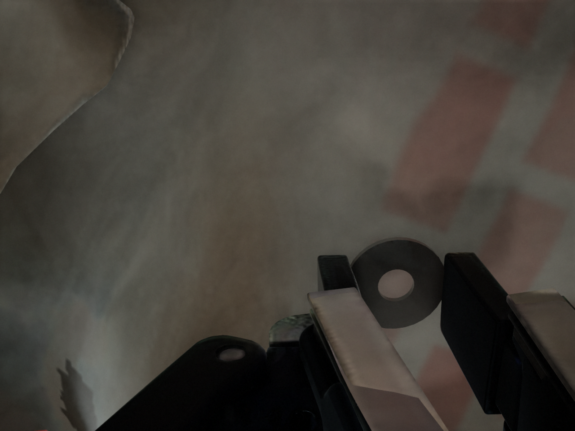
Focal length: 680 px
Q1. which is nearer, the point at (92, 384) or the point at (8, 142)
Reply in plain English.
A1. The point at (8, 142) sits closer.

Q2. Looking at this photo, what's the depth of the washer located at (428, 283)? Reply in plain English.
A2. Looks like 6.6 inches.

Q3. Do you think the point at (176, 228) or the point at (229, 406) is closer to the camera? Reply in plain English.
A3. The point at (229, 406), by the look of it.

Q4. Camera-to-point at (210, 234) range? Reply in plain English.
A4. I'd say 7.5 inches.

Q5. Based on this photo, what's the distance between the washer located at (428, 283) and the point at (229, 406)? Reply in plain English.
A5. Estimated: 2.8 inches.

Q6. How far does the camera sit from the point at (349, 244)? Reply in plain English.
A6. The depth is 8.1 inches.

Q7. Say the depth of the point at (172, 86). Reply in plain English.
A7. 7.0 inches or so.

